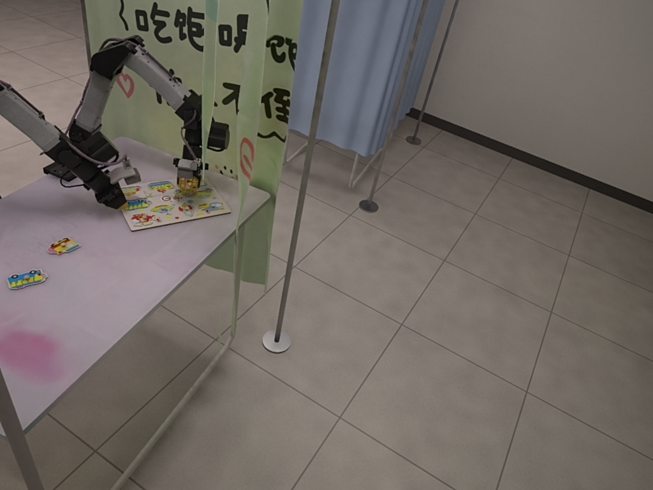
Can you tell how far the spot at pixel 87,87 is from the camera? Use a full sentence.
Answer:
The spot at pixel 87,87 appears at a camera distance of 4.7 feet.
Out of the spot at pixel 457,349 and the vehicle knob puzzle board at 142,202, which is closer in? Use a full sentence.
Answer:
Measured from the camera, the closer of the spot at pixel 457,349 and the vehicle knob puzzle board at 142,202 is the vehicle knob puzzle board at 142,202.
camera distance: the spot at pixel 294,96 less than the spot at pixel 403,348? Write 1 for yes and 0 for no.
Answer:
0
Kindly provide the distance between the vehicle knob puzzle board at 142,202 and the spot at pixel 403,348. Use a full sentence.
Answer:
distance from the vehicle knob puzzle board at 142,202 to the spot at pixel 403,348 is roughly 4.2 feet
